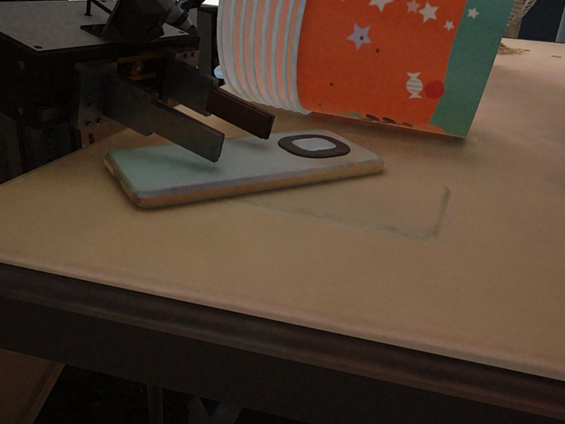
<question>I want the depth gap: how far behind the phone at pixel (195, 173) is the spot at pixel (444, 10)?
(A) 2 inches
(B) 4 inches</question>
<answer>A</answer>
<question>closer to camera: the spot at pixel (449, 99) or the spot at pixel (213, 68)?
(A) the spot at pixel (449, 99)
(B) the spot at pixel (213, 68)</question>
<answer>A</answer>
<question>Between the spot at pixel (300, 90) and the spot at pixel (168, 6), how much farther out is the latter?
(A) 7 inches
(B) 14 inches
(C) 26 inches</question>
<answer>C</answer>
